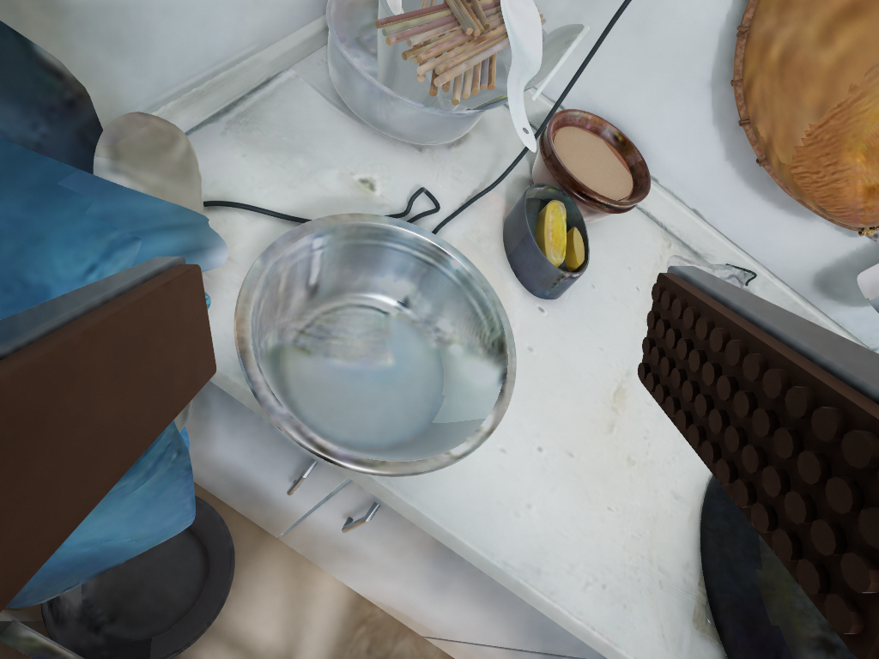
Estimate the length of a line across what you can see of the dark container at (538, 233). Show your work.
True span ≈ 12.3 cm
Edges: (512, 207), (581, 276)
Span in the image = √((581 - 512)² + (276 - 207)²) = 98 px
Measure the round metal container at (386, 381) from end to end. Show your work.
True span ≈ 24.0 cm
Edges: (243, 279), (506, 410)
Span in the image = √((506 - 243)² + (410 - 279)²) = 294 px
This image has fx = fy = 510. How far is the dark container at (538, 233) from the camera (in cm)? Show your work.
Depth = focal length × true span / span in the image = 510 × 12.3 / 98 = 64.0 cm
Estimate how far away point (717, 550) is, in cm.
54.8
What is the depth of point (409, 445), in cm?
46.6
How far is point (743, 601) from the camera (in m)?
0.514
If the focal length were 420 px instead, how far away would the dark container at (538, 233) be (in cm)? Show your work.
Depth = focal length × true span / span in the image = 420 × 12.3 / 98 = 52.7 cm
